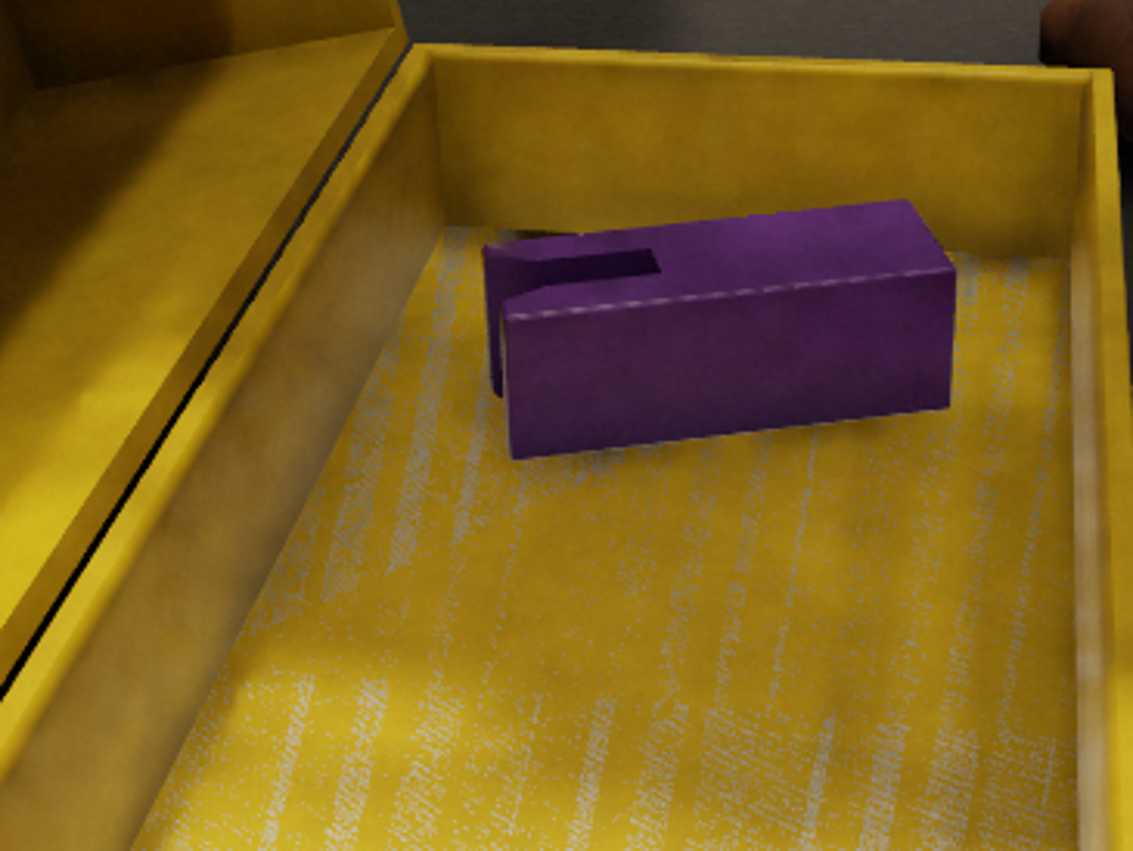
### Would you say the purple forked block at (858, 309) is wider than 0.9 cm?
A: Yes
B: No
A

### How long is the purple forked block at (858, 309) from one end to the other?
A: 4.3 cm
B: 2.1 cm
A

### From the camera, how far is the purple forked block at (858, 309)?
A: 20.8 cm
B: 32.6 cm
A

